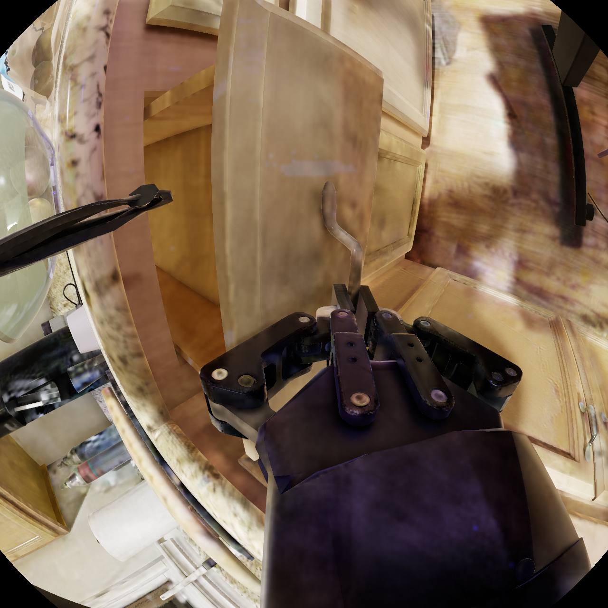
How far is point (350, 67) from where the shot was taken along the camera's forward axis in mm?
111

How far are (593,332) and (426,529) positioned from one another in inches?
35.15

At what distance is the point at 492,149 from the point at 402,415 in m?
0.88

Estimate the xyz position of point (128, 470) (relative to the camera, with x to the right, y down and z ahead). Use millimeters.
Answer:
(-609, 578, 673)

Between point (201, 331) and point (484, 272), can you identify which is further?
point (484, 272)

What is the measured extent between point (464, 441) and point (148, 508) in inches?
29.72

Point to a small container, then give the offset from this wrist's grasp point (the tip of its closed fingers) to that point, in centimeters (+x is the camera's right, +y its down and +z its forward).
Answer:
(75,319), offset (-45.5, 3.3, 20.5)

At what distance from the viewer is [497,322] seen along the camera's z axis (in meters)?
0.49

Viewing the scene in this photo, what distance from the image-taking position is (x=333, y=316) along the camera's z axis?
0.398ft

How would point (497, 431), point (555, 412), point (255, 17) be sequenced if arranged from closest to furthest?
point (497, 431) < point (255, 17) < point (555, 412)

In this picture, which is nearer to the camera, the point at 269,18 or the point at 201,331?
the point at 269,18

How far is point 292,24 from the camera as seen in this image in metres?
0.07

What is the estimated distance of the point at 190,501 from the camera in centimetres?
26.5

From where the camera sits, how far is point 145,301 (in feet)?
0.73

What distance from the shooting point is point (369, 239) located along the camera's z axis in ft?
1.71

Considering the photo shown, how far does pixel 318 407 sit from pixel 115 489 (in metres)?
1.01

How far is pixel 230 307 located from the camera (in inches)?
5.11

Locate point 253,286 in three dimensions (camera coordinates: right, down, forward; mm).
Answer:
(-24, -8, 128)
